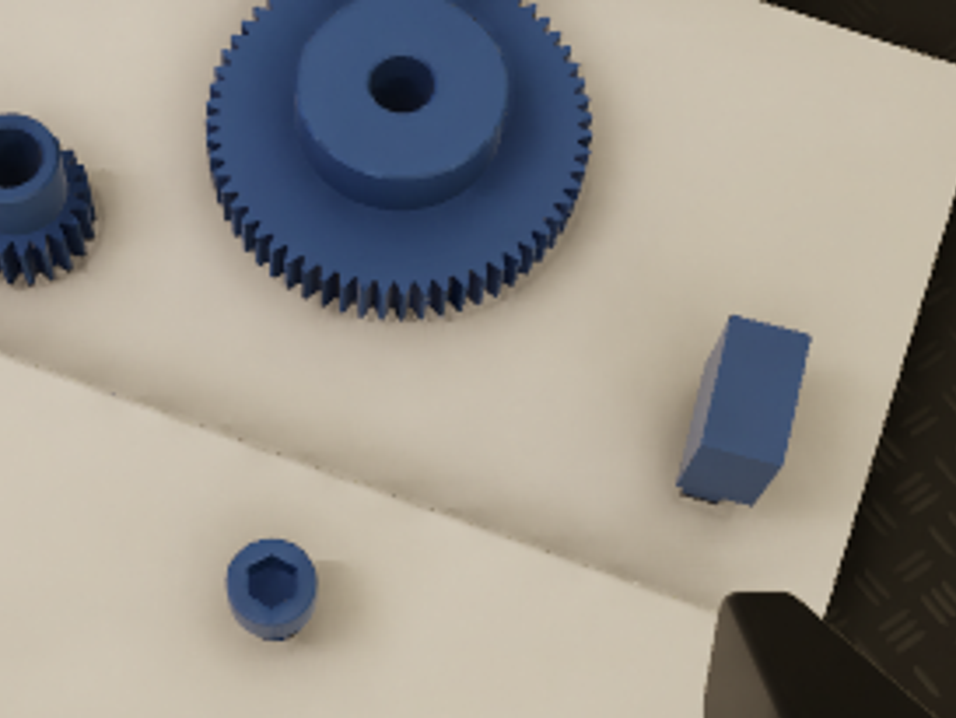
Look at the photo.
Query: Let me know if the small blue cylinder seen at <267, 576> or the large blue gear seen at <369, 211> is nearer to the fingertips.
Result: The small blue cylinder.
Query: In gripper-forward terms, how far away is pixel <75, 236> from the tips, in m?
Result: Roughly 0.17m.
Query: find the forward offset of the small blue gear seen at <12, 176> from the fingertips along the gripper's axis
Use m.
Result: Roughly 0.18m.
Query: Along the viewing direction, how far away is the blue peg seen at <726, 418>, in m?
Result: Roughly 0.25m.
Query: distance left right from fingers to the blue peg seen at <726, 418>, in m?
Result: Right by 0.06m.
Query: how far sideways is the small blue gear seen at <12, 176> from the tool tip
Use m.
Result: Left by 0.05m.
